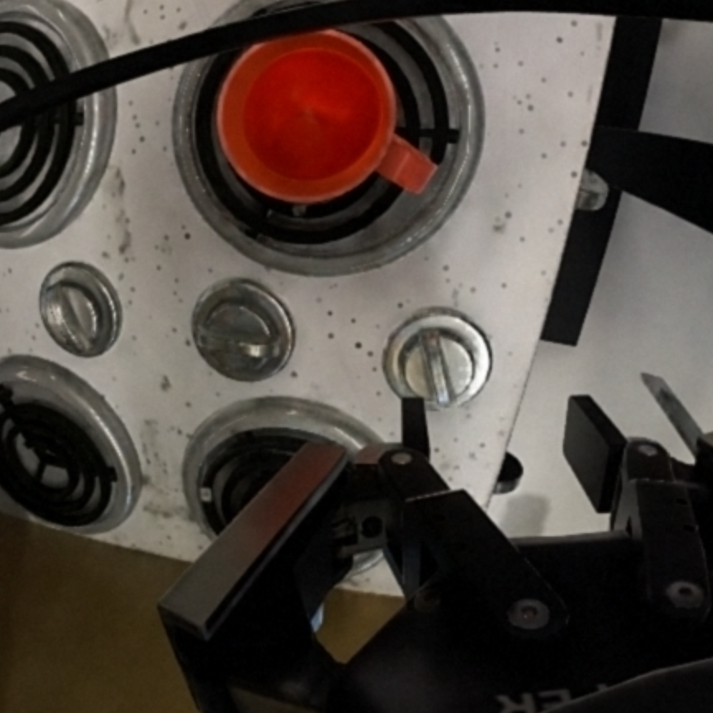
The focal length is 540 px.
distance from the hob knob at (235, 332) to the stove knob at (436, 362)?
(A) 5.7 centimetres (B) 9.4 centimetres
B
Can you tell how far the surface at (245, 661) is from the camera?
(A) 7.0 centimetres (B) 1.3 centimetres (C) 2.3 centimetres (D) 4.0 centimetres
A
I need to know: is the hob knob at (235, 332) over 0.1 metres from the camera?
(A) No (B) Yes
B
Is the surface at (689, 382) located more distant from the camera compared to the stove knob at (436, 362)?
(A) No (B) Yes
B
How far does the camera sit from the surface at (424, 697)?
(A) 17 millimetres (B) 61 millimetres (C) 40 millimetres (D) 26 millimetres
B
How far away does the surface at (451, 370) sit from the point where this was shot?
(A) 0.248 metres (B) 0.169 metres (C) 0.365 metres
A
